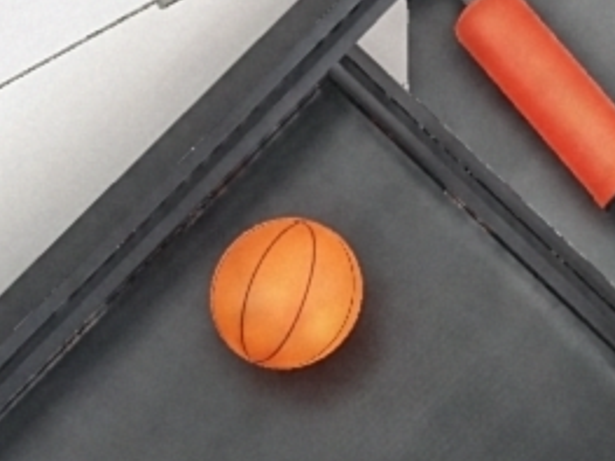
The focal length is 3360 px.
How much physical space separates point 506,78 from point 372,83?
2.40 inches

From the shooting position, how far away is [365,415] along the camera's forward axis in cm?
150.7

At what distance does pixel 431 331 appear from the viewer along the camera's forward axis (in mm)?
1512

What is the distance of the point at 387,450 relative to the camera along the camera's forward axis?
1.50 m

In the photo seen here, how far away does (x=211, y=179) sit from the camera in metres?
1.51

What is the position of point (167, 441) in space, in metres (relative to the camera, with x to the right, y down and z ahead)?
(-0.063, 0.095, 1.511)

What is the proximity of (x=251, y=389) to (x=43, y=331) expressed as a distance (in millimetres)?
97

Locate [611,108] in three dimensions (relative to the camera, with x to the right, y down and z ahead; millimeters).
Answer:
(136, -54, 1501)

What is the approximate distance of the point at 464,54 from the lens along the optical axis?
5.031 ft

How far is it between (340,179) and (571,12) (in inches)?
5.13

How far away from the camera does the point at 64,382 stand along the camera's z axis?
152.0cm

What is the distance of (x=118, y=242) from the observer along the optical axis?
1.51m

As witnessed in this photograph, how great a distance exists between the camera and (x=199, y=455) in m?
1.51

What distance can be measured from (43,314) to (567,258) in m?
0.23
